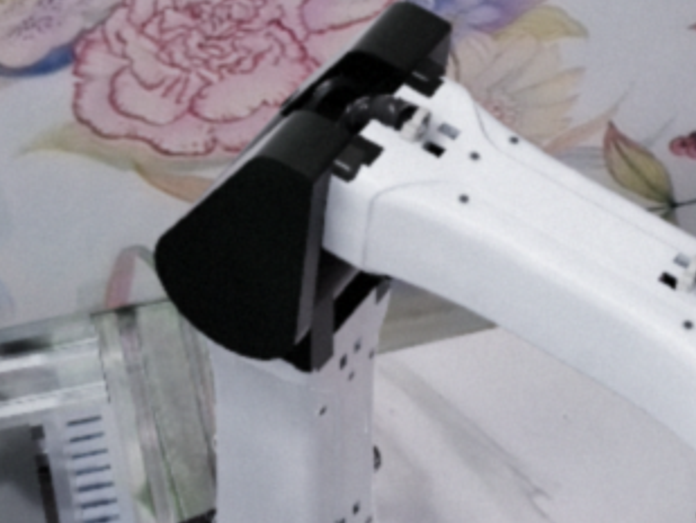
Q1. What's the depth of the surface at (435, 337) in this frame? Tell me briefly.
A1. In this image, the depth of the surface at (435, 337) is roughly 6.9 ft.

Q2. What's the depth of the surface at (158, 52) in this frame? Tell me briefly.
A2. In this image, the depth of the surface at (158, 52) is roughly 6.7 ft.

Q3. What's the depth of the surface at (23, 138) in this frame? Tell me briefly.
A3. In this image, the depth of the surface at (23, 138) is roughly 6.7 ft.

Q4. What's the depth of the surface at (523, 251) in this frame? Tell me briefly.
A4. In this image, the depth of the surface at (523, 251) is roughly 4.9 ft.

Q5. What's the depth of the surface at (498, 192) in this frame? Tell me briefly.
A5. In this image, the depth of the surface at (498, 192) is roughly 5.0 ft.

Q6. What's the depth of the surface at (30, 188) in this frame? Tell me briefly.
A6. In this image, the depth of the surface at (30, 188) is roughly 6.8 ft.

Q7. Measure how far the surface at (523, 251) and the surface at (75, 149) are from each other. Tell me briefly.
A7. Straight-line distance, the surface at (523, 251) to the surface at (75, 149): 1.9 ft.

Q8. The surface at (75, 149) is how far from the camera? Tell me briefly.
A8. The camera is separated from the surface at (75, 149) by 6.8 ft.

